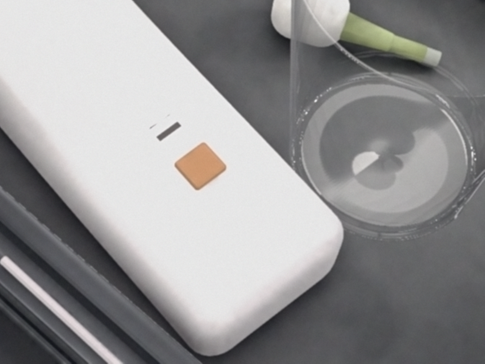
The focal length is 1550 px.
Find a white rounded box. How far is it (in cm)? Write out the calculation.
Position in the image: (75, 63)
Edges: (46, 180), (186, 58)
Apparent span = √((186 - 46)² + (180 - 58)²) = 186 px
Physical span ≈ 5.1 cm
Depth = focal length · physical span / apparent span = 1550 · 5.1 / 186 = 42.5 cm
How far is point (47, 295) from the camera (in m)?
0.397
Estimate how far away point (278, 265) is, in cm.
40.0
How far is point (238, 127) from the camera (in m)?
0.420
